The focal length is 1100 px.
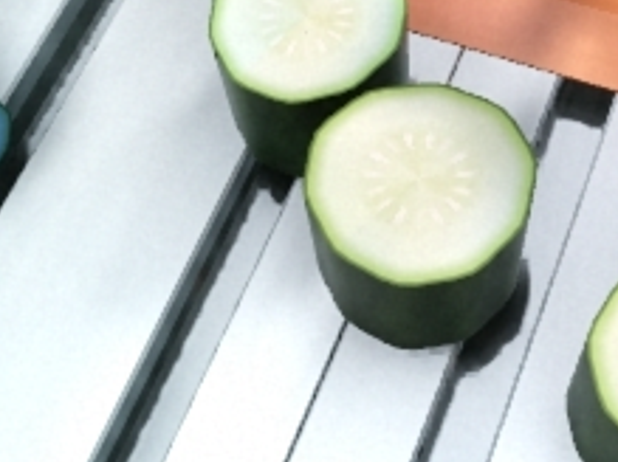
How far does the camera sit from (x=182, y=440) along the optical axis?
0.164 metres

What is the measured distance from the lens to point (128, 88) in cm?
19.4

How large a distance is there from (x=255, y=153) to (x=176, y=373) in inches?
1.53

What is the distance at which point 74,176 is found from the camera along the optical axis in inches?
7.36

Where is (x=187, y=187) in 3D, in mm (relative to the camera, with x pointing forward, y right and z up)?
(184, -20, 7)

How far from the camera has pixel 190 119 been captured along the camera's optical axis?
19.0 centimetres

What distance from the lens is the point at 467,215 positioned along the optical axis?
0.150 m

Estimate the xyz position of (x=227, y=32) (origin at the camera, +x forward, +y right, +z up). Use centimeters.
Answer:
(16.8, -1.2, 3.0)

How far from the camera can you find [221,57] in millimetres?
167

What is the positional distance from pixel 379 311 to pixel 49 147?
0.069m

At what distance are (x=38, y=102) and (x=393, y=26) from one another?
3.05 inches

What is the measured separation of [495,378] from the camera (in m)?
0.177

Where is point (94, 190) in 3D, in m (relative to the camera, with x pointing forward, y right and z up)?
(0.185, -0.036, 0.007)

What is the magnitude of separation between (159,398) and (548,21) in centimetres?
9.2

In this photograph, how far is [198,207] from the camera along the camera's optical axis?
0.182 metres

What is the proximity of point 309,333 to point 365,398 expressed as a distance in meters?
0.014

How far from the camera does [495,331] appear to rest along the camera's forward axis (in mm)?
181

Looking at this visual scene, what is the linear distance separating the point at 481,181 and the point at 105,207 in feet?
0.216
